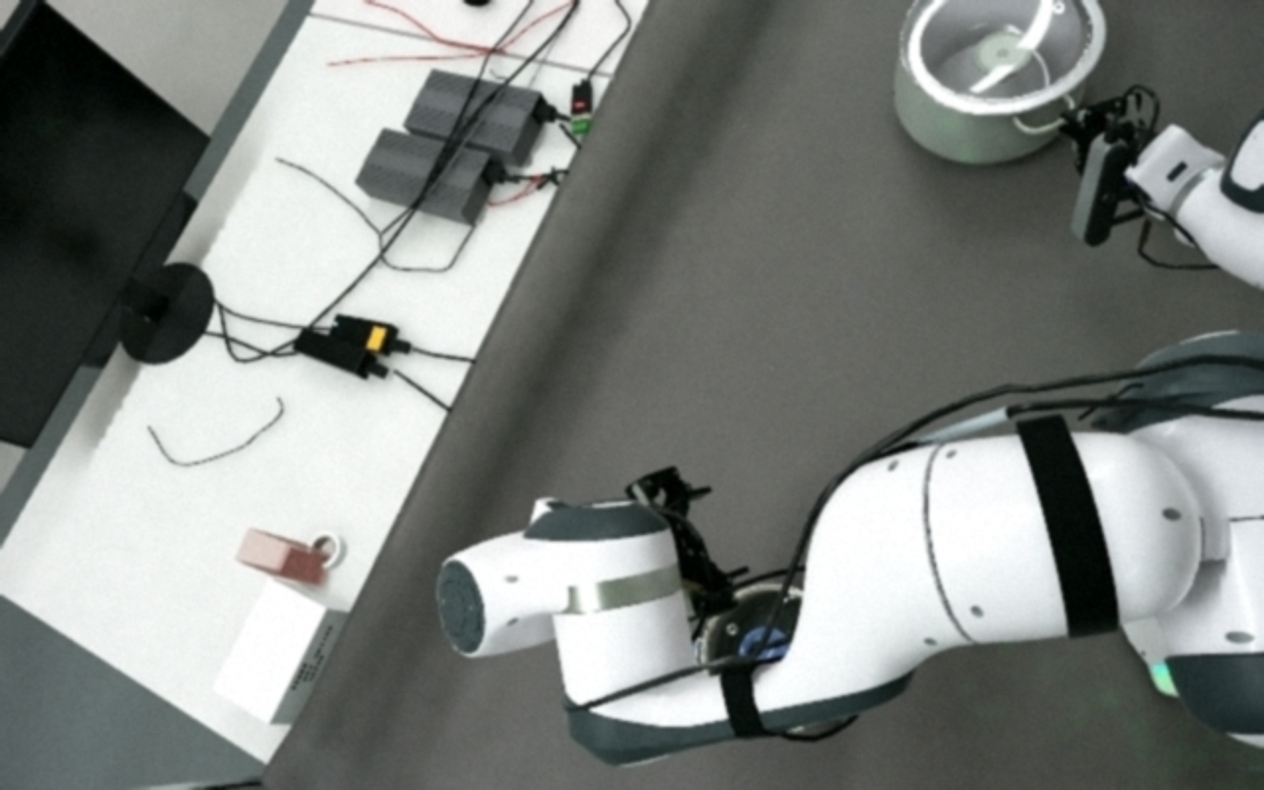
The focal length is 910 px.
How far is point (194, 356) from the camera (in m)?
1.608
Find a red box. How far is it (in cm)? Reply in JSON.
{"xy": [257, 552], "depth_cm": 134.8}
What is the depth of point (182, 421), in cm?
156.9
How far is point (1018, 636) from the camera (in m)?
0.465
